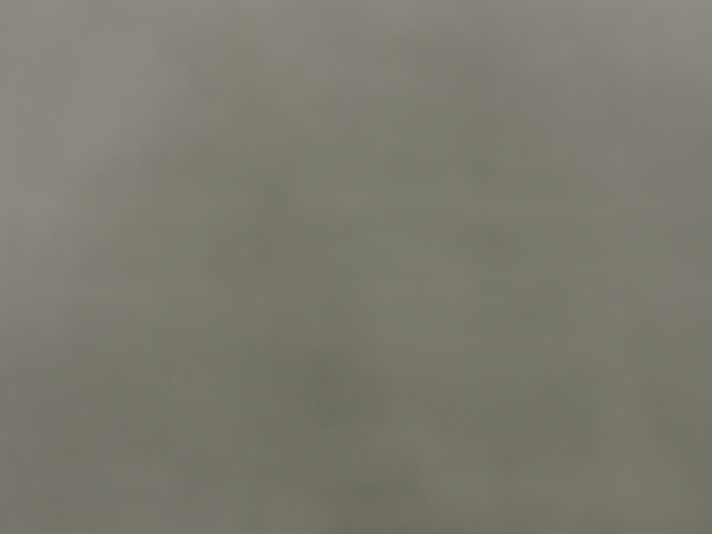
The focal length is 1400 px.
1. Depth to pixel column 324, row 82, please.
About 11.1 cm.
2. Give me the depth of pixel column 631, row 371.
Around 11.0 cm.
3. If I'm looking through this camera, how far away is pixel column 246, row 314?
11.1 cm, roughly.
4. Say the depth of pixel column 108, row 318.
Somewhere near 11.2 cm.
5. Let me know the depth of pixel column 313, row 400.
11.1 cm, roughly.
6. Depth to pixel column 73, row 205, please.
The camera is 11.2 cm from pixel column 73, row 205.
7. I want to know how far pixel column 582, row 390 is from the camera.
Somewhere near 11.0 cm.
